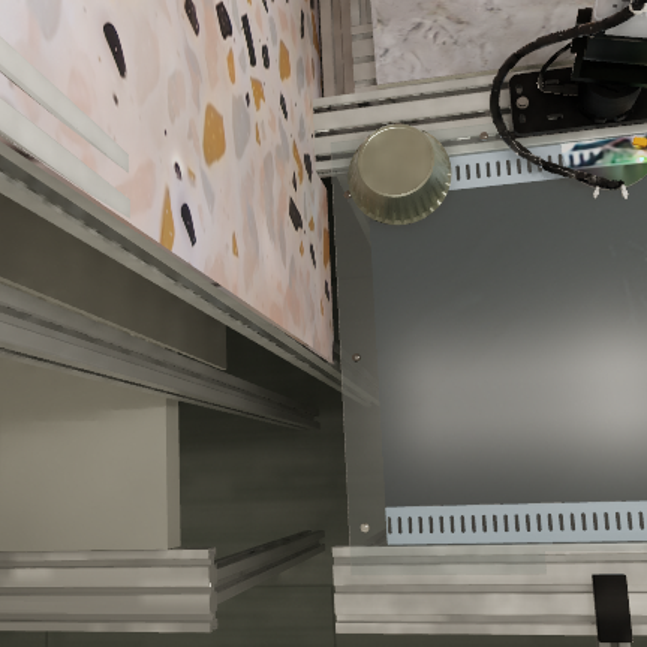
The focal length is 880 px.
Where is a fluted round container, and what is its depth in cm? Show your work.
Position in the image: (384, 180)
Opposite edges: (362, 211), (435, 138)
Size in the image = sqrt((435 - 362)**2 + (211 - 138)**2) = 103 px
Physical size ~ 11.3 cm
Depth = focal length * physical size / size in the image = 880 * 11.3 / 103 = 96.5 cm
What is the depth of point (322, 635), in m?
1.68
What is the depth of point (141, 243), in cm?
50.5
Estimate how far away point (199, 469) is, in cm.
178.7
